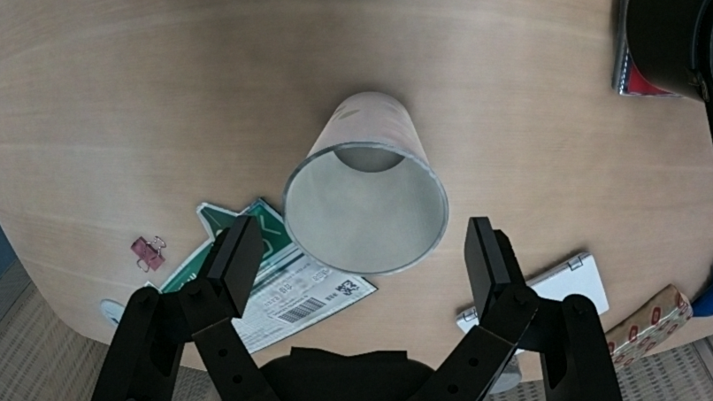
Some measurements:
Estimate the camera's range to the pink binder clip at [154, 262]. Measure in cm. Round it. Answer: Around 29 centimeters
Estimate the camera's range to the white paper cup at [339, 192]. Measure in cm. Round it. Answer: Around 21 centimeters
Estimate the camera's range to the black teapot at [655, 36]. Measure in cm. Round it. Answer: Around 16 centimeters
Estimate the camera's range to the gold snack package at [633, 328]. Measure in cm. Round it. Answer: Around 34 centimeters
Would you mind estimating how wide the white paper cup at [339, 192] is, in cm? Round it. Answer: Around 7 centimeters
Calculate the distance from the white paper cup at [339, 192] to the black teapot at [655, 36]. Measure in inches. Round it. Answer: Around 8 inches
